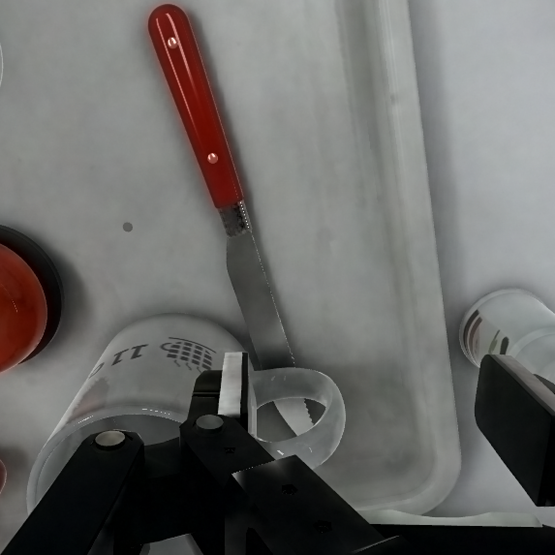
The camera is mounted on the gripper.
What depth does the camera see the surface at column 262, row 474 at? I need it in centimetres. Leave out the unit.
9.3
Given the red handled knife @ column 229, row 194 and the surface at column 224, row 395, return the one closer to the camera.
surface at column 224, row 395
How far away from the viewer does the surface at column 239, row 161 sit? I need it in centimetres. Leave out the unit.
27.1
quick q: the surface at column 519, row 126 under 54 cm from the cam? Return a boolean.
True
